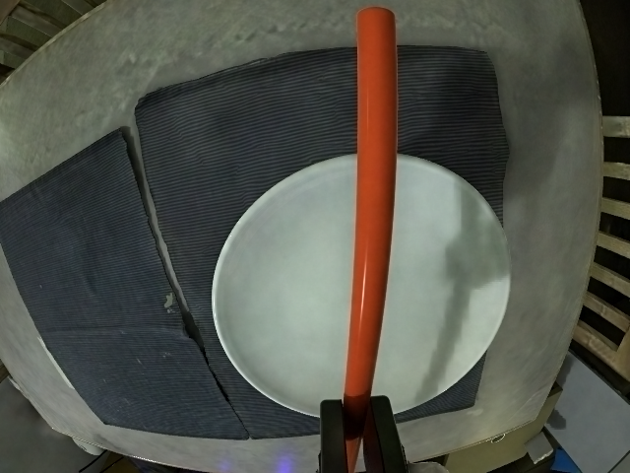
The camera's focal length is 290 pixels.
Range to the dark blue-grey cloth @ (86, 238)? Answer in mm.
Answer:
251 millimetres
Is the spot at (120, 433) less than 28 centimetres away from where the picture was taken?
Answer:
No
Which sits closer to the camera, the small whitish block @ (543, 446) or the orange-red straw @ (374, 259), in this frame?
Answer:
The orange-red straw
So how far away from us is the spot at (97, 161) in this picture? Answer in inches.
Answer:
8.9 inches
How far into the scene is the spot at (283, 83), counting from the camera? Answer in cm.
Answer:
20.8 centimetres
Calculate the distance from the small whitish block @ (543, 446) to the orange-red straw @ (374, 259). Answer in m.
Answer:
1.674 metres
